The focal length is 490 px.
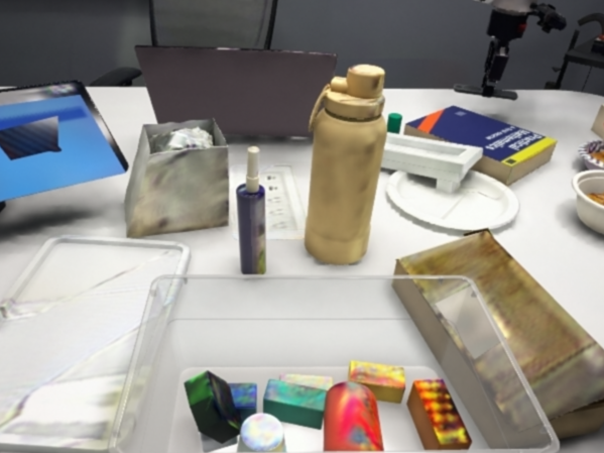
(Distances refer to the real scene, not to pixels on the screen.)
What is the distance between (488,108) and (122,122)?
0.89 m

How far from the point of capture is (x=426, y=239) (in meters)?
0.77

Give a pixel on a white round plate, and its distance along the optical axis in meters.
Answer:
(494,198), 0.886 meters

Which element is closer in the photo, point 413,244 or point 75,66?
point 413,244

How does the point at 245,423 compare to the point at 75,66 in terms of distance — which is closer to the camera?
the point at 245,423

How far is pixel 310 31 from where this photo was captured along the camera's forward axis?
2254mm

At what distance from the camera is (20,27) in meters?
2.08

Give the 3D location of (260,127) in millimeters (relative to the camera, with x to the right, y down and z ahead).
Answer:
(-86, -204, 1025)

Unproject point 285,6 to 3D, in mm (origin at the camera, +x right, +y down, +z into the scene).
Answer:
(-72, -953, 2181)

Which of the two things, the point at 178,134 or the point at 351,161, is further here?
the point at 178,134

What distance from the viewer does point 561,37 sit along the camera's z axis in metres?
2.43

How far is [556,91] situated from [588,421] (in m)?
1.16

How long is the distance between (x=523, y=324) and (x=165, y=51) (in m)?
0.70

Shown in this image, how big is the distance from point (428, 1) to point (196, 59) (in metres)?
1.73

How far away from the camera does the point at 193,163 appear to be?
0.70 m

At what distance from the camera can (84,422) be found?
46.3 cm

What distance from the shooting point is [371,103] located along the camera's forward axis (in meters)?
0.58

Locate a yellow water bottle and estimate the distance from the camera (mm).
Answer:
[335, 158], 614 mm

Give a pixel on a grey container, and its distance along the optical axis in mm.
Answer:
(179,195), 719 mm

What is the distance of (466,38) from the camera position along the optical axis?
237.2cm

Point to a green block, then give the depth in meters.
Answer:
(284, 395), 0.471 meters
